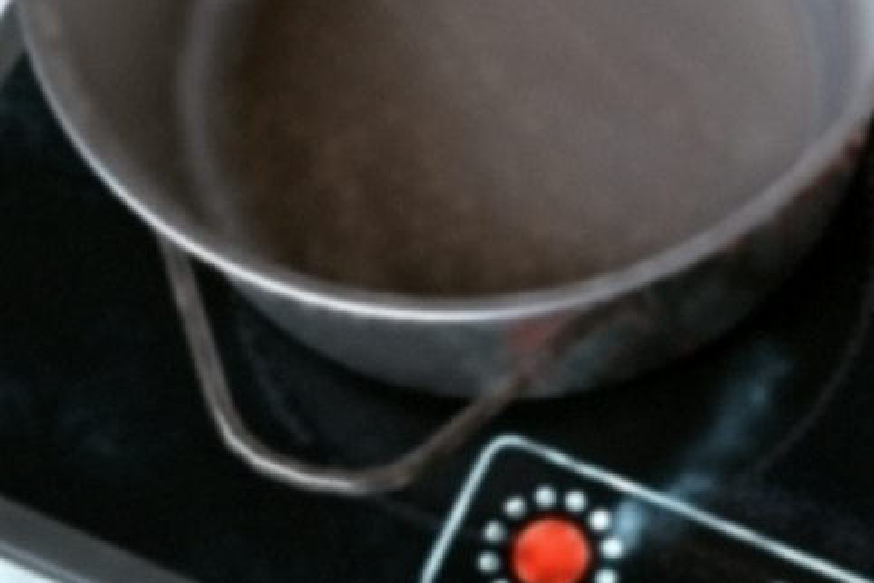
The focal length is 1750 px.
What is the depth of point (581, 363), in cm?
24.0
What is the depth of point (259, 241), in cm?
26.9
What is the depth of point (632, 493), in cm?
25.5
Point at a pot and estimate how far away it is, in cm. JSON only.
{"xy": [688, 96], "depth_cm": 27.5}
